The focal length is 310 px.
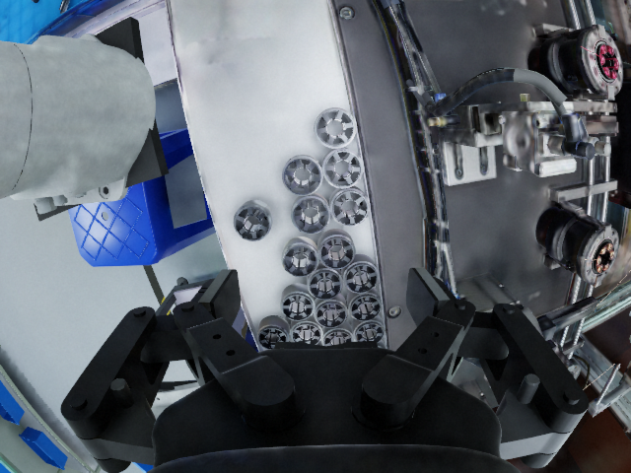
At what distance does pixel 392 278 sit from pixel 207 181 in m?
0.208

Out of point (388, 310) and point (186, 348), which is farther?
point (388, 310)

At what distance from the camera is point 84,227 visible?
658mm

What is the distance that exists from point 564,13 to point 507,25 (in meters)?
0.104

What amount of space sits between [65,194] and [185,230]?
66.2 centimetres

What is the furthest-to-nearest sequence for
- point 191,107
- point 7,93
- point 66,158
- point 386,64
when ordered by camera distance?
point 191,107
point 386,64
point 66,158
point 7,93

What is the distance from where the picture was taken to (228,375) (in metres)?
0.061

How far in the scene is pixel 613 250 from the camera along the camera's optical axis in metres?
0.197

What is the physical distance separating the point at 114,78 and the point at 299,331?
0.992 feet

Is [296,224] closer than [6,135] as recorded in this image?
No

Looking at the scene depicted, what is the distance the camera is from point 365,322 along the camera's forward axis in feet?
1.033

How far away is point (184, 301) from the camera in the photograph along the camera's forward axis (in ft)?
3.661

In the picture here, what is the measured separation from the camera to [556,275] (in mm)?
312

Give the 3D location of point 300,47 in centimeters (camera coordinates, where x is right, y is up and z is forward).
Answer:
(-1.4, 17.0, 23.8)

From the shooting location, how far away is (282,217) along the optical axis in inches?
11.57

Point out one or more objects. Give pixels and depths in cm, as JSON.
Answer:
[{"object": "hose", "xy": [485, 78], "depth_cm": 12.2}, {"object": "grey stator core", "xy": [290, 171], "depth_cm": 25.8}, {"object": "grey spoked cylinder", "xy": [340, 135], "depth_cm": 24.6}]

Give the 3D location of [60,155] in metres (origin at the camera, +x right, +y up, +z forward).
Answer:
(-0.177, 0.056, 0.154)

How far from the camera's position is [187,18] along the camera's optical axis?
22.2cm
